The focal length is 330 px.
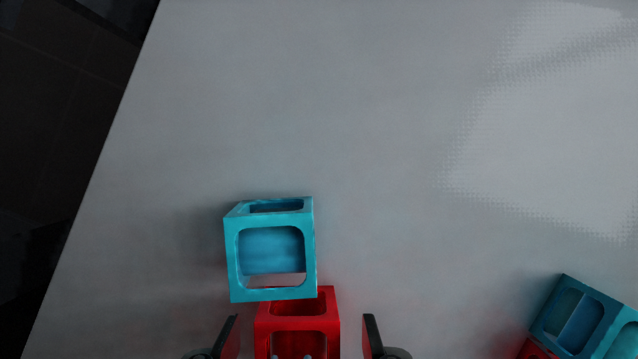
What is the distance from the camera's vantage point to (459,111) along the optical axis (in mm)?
205

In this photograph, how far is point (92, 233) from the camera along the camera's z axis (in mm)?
210

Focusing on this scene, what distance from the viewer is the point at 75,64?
979mm

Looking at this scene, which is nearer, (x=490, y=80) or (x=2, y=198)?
(x=490, y=80)

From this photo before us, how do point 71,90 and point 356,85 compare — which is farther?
point 71,90

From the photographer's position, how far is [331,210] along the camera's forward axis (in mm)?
210

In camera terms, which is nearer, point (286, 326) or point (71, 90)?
point (286, 326)

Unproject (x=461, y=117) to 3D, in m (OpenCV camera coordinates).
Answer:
(0.089, -0.039, 0.205)

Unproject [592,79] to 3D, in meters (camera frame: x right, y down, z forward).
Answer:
(0.169, -0.062, 0.204)

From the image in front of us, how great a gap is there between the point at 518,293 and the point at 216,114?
226 millimetres

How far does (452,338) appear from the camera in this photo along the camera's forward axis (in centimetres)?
22.0

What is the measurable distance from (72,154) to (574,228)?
47.83 inches

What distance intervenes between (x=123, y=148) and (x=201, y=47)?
0.260 feet

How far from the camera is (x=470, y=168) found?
209 mm

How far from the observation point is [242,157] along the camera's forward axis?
206 mm

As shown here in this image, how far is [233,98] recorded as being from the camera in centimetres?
20.3

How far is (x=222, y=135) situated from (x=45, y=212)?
1.142 meters
